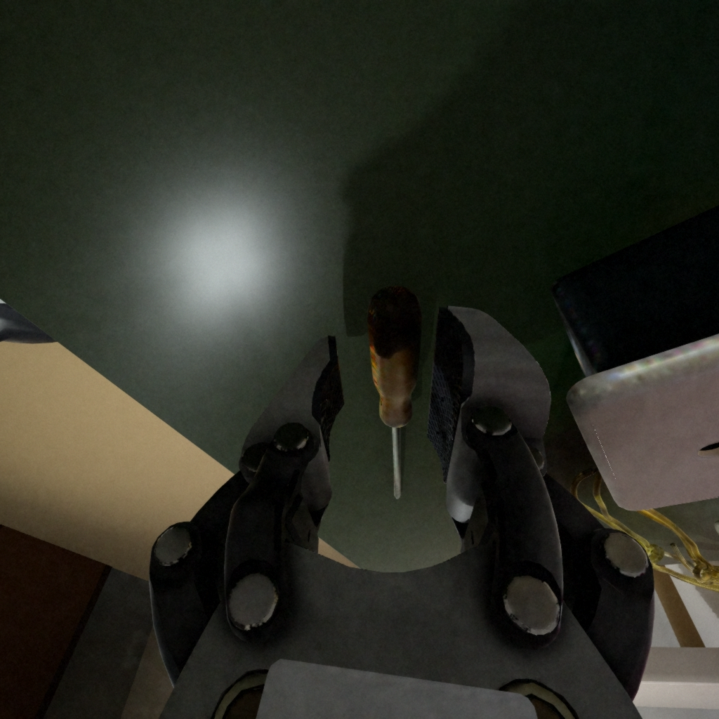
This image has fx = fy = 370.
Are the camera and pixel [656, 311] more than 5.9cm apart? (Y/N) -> Y
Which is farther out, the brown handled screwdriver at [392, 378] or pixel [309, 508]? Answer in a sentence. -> As for the brown handled screwdriver at [392, 378] and pixel [309, 508], the farther away is the brown handled screwdriver at [392, 378].
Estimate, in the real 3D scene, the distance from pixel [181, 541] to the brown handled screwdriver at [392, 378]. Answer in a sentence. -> The actual distance between pixel [181, 541] and the brown handled screwdriver at [392, 378] is close to 8cm.
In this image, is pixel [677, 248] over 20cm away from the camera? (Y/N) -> N
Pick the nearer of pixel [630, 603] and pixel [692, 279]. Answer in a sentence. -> Out of pixel [630, 603] and pixel [692, 279], closest to the camera is pixel [630, 603].
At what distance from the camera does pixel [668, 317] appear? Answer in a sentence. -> Seen from the camera, pixel [668, 317] lies at a depth of 9cm.
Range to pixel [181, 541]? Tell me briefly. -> The image puts pixel [181, 541] at a depth of 8cm.
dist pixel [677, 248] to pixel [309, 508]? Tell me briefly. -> Going straight from pixel [677, 248] to pixel [309, 508] covers 12cm.
